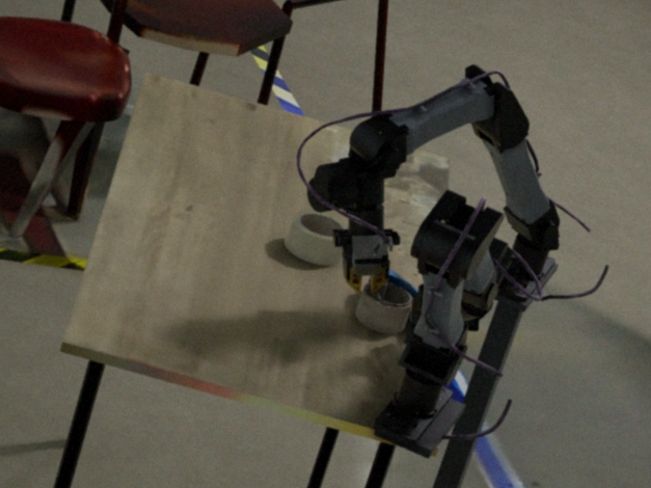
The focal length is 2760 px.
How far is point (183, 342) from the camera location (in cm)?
421.3

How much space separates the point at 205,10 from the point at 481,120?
1.890 m

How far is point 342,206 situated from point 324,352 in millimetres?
232

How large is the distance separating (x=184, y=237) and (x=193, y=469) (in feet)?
3.069

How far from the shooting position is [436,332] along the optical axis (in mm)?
4078

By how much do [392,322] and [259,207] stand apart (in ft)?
1.366

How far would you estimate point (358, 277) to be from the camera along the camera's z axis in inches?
173.40

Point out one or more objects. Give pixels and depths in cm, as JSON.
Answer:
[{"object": "red plastic chair", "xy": [16, 48], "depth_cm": 586.0}, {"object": "empty grey tape core", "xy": [377, 318], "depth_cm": 441.7}]

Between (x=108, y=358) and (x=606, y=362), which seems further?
(x=606, y=362)

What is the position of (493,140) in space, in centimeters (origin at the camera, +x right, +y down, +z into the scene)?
(27.3, -16.8, 447.7)

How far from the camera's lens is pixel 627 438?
19.622 ft

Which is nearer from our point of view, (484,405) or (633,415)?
(484,405)

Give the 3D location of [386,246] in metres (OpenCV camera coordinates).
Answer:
(0.096, 0.004, 4.311)

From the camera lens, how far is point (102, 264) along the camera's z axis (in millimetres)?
4367

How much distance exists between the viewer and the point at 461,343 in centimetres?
415.8

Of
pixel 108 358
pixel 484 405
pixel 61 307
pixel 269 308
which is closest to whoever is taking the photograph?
pixel 108 358

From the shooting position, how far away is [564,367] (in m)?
6.203

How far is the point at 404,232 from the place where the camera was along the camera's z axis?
4.794m
